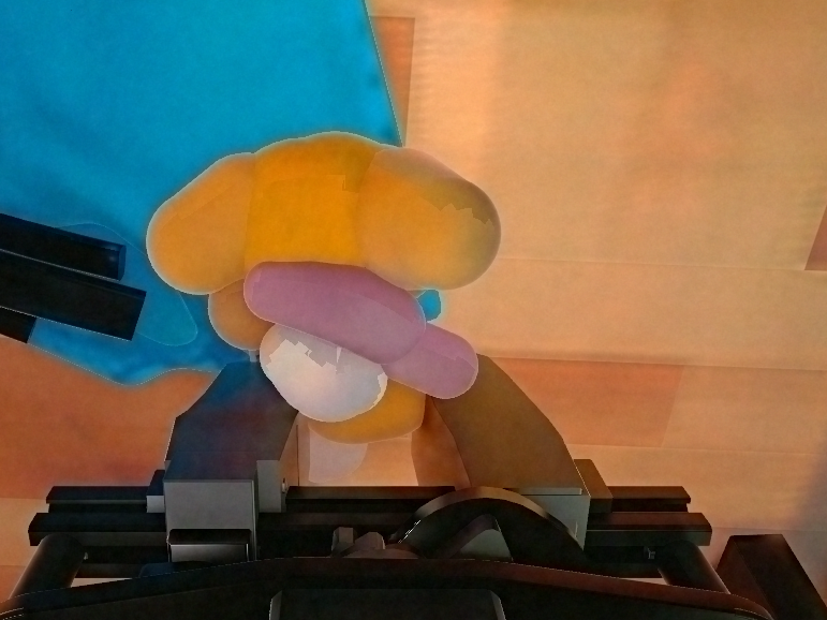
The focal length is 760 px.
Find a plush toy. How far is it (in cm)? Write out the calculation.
Position in the image: (380, 224)
Edges: (259, 149), (443, 398)
Size in pixels = sqrt((443 - 259)**2 + (398 - 149)**2) = 310 px
Real size ~ 4.9 cm
Distance = focal length * real size / size in pixels = 760 * 4.9 / 310 = 12.0 cm
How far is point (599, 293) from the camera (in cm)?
20.1
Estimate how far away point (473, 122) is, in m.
0.181
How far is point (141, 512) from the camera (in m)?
0.116
